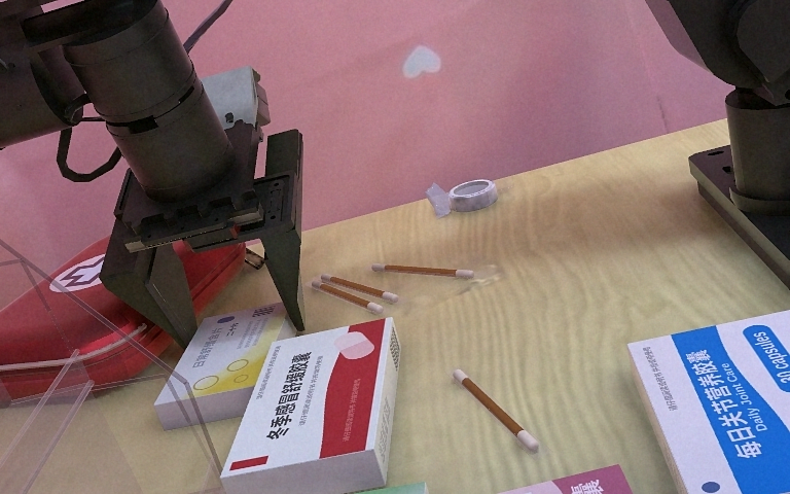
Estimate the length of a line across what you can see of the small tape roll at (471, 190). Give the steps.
Real span ≈ 6.8 cm
Opposite edges: (430, 201), (514, 184)
Apparent span = √((514 − 430)² + (201 − 184)²) = 86 px
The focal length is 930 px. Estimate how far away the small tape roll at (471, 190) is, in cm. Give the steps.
Depth = focal length × real span ÷ apparent span = 930 × 6.8 ÷ 86 = 73.5 cm
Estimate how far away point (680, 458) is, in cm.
33.8
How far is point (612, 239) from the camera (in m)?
0.580
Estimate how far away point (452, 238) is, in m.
0.652
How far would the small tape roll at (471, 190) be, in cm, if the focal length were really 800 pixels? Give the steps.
Depth = focal length × real span ÷ apparent span = 800 × 6.8 ÷ 86 = 63.3 cm
